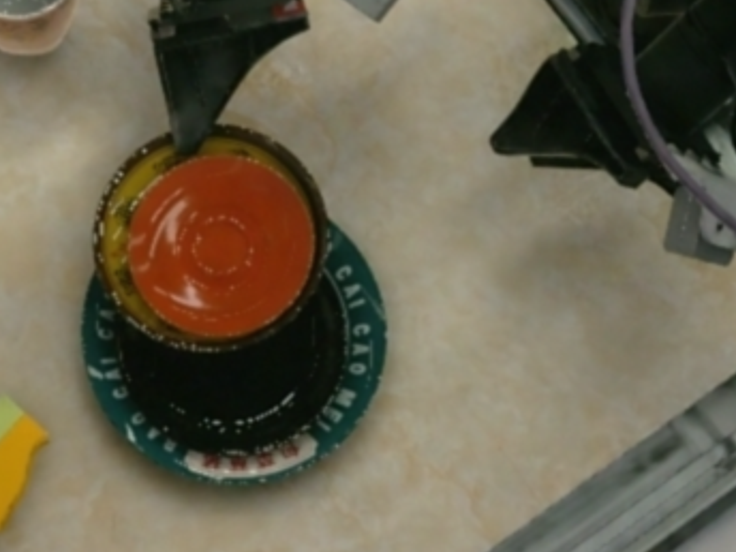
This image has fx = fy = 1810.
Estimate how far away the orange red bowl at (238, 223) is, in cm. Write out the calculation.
Actual size: about 12.1 cm
Opposite edges: (126, 246), (314, 246)
Apparent size = 314 - 126 = 188 px
Distance from the camera = focal length * actual size / apparent size = 1810 * 12.1 / 188 = 116.5 cm
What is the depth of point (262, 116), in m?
1.28
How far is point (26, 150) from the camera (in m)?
1.26
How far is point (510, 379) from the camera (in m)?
1.22
